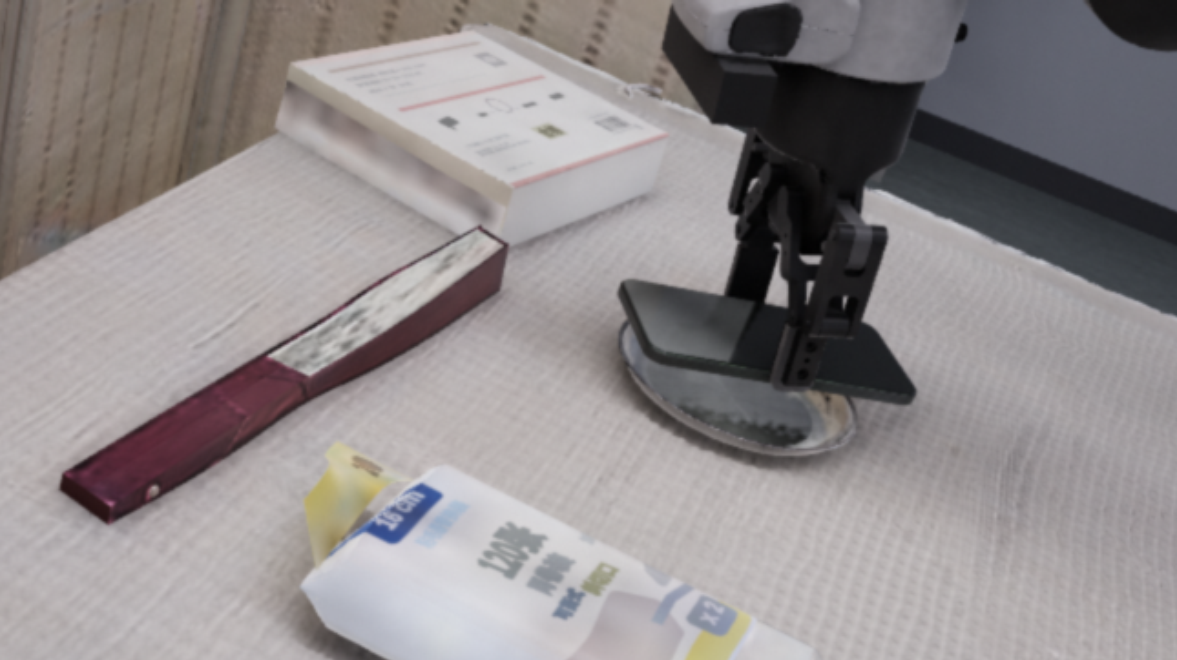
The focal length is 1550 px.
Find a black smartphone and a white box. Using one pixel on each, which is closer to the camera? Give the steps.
Black smartphone: pixel (652, 309), depth ≈ 80.9 cm
White box: pixel (400, 135), depth ≈ 91.5 cm
Compare the depths: 80.9 < 91.5
Answer: black smartphone
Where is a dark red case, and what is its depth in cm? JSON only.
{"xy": [205, 431], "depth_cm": 64.2}
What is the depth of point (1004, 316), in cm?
107.9
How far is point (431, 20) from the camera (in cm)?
140.1
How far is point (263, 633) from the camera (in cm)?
57.1
